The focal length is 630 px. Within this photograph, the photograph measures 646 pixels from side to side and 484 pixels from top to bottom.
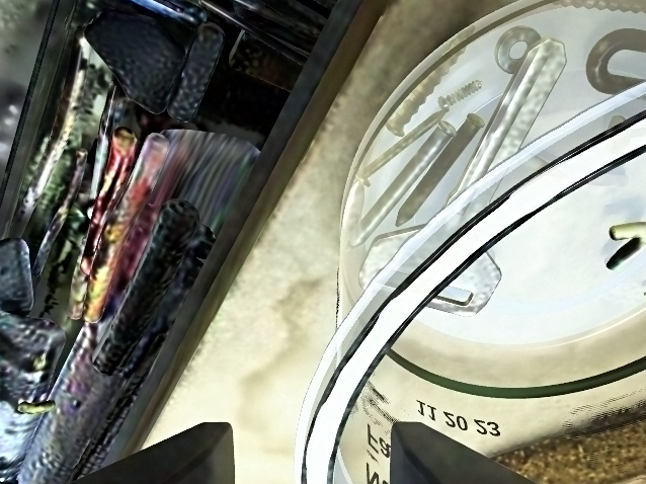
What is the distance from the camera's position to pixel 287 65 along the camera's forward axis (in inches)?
11.29

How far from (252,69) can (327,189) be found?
0.173 meters

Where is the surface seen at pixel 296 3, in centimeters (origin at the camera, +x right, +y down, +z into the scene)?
(-1.1, -10.0, 26.4)

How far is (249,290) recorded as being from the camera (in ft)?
0.477

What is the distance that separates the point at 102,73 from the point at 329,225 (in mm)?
240

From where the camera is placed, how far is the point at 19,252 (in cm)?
33.7

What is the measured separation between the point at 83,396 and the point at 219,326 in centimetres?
26.2

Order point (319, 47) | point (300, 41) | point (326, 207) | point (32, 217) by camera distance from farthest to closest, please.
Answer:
point (32, 217) > point (300, 41) > point (319, 47) > point (326, 207)

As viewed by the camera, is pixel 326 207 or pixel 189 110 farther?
pixel 189 110

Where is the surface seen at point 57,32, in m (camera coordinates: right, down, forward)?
(-0.119, -0.094, 0.284)

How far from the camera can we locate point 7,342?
0.340 metres

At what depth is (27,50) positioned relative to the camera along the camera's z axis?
1.007 metres

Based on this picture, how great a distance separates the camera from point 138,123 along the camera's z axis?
342 millimetres

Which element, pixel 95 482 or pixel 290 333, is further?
pixel 290 333

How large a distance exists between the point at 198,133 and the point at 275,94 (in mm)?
60

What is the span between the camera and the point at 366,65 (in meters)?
0.117

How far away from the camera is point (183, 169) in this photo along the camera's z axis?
0.301 meters

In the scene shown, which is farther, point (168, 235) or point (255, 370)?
point (168, 235)

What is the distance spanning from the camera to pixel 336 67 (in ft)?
0.421

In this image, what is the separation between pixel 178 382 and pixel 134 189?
165 mm

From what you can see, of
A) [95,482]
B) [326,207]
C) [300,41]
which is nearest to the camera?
[95,482]

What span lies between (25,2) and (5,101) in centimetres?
17.4

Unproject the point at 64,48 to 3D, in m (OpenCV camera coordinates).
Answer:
(-0.131, -0.098, 0.319)
